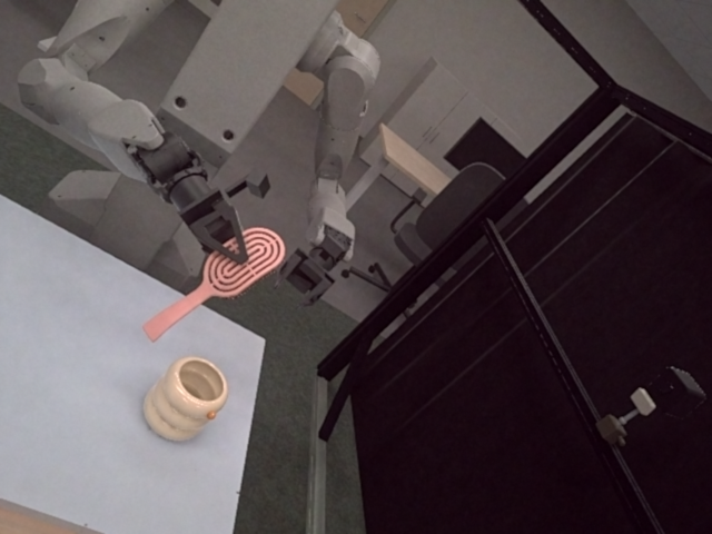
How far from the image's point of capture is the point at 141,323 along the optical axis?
0.936 m

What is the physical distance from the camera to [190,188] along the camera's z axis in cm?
74.0

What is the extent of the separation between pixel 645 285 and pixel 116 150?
1295 mm

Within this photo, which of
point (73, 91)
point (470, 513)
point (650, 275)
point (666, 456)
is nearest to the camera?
point (73, 91)

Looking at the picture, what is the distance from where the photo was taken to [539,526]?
51.29 inches

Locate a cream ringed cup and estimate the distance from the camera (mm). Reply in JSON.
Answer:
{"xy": [176, 415], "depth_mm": 775}

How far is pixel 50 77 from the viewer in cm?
94.3

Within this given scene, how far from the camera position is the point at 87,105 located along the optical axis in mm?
859

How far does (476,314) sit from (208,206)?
1.344 m

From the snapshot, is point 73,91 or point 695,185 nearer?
point 73,91

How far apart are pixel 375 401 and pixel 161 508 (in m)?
1.446

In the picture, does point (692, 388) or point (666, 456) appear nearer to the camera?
point (692, 388)

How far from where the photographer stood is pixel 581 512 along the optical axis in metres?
1.229

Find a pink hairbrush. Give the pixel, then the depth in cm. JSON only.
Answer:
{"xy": [157, 322], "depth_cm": 70.5}

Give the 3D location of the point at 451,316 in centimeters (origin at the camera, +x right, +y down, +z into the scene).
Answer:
(36.8, 19.2, 200.2)

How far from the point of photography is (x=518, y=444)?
1474mm

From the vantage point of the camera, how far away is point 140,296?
3.217 feet

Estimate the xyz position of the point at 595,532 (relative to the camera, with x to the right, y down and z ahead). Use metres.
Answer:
(0.536, 0.593, 1.156)

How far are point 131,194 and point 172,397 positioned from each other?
0.715 metres
